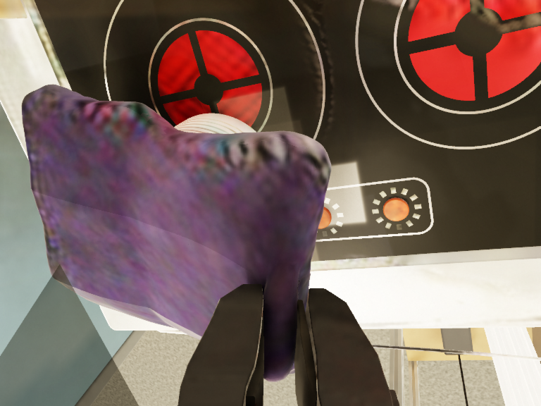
pixel (524, 15) z-depth (inches): 5.8
straight-line distance pixel (73, 266) to pixel (524, 15) (inches): 7.6
greater camera distance (pixel (396, 292), pixel (318, 121)): pixel (396, 292)
pixel (3, 208) distance to camera (inches): 14.3
pixel (73, 266) distance from lens (inches): 6.2
which farther pixel (249, 21) vs pixel (491, 302): pixel (491, 302)
